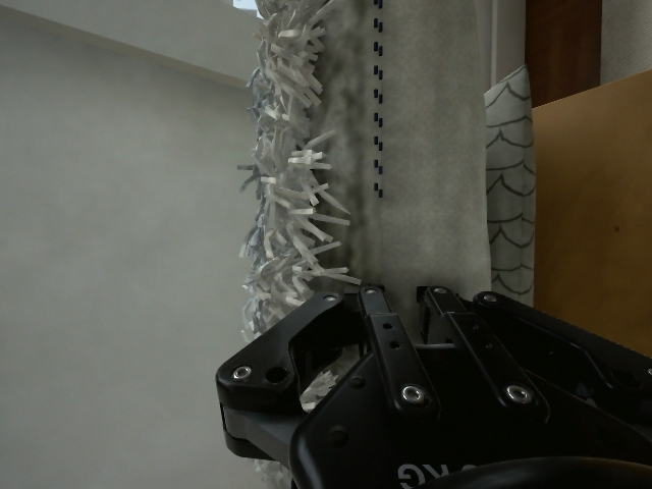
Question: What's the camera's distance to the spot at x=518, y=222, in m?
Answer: about 0.285 m

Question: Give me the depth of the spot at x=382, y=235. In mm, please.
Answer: about 133 mm

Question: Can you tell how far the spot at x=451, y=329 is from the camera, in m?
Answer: about 0.095 m

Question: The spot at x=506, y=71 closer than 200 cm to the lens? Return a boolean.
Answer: true

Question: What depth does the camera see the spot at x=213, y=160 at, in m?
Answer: about 0.506 m

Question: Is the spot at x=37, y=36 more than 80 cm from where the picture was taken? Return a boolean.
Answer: false

